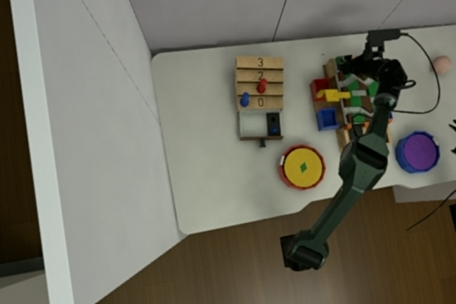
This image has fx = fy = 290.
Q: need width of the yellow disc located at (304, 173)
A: Something like 12.4 cm.
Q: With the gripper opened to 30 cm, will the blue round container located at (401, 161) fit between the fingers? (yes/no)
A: yes
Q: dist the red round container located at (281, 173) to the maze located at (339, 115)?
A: Just about 30.8 cm.
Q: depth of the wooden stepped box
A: Maybe 94.5 cm.
